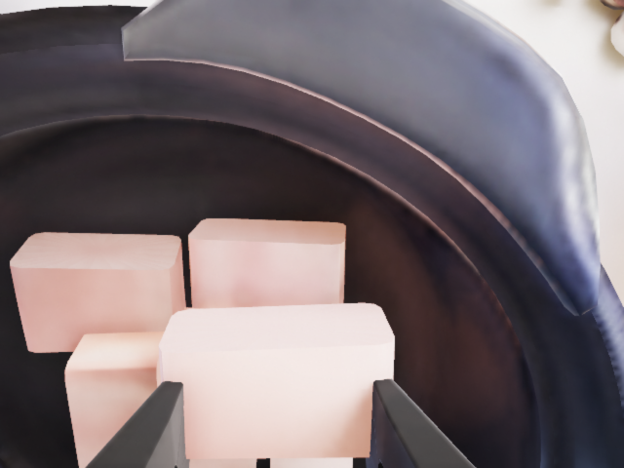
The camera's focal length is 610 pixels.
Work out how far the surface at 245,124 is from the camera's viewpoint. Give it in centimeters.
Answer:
9.9 centimeters
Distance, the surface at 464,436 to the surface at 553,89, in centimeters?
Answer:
10.7 centimeters
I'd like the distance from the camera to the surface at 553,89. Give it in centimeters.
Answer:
8.6 centimeters
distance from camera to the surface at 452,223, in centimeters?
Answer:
10.5 centimeters
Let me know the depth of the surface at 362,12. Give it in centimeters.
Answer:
8.1 centimeters
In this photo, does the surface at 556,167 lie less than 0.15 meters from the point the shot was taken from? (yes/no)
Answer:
yes
